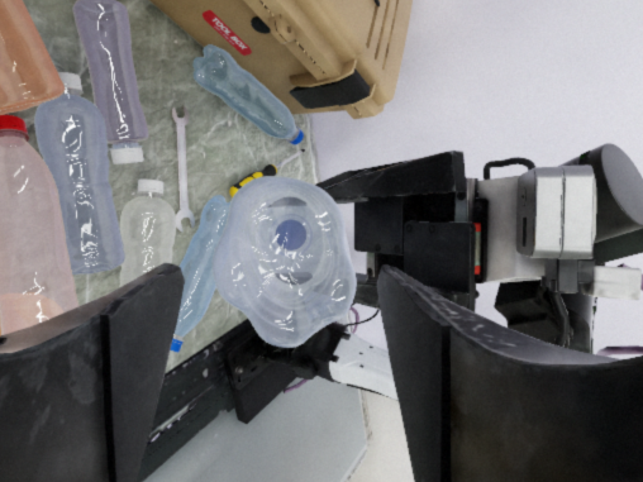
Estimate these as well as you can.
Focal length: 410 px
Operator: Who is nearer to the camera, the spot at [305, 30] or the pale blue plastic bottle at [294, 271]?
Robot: The pale blue plastic bottle at [294, 271]
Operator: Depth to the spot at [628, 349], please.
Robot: 30.3 cm
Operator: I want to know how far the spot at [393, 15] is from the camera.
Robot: 59.5 cm
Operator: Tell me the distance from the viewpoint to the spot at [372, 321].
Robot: 98.3 cm
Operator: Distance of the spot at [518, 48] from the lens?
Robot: 64.4 cm
